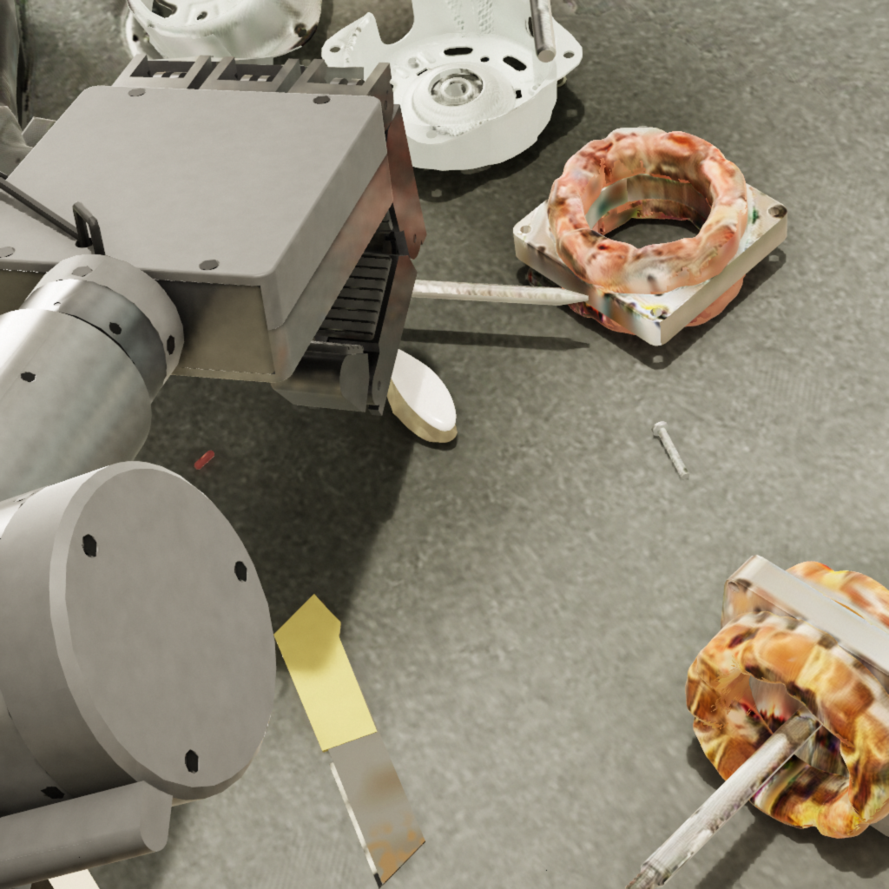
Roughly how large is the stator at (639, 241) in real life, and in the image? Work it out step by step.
Actual span ≈ 7.5 cm
Edge pixels: (578, 314), (718, 150)
Span in pixels = √((718 − 578)² + (314 − 150)²) = 216 px
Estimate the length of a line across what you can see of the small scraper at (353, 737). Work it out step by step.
Actual span ≈ 1.8 cm
Edge pixels: (322, 751), (377, 728)
Span in pixels = √((377 − 322)² + (751 − 728)²) = 60 px
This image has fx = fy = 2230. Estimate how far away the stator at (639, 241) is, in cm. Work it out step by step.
Distance from the camera = focal length × actual span ÷ span in pixels = 2230 × 7.5 ÷ 216 = 77.4 cm
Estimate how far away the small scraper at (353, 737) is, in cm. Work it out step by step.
Distance from the camera = focal length × actual span ÷ span in pixels = 2230 × 1.8 ÷ 60 = 66.9 cm
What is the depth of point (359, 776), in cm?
67.8
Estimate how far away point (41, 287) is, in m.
0.58
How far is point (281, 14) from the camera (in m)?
0.87
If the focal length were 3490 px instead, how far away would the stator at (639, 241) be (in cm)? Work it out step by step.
Distance from the camera = focal length × actual span ÷ span in pixels = 3490 × 7.5 ÷ 216 = 121.2 cm
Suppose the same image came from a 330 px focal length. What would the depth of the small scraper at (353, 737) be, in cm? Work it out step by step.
Distance from the camera = focal length × actual span ÷ span in pixels = 330 × 1.8 ÷ 60 = 9.9 cm
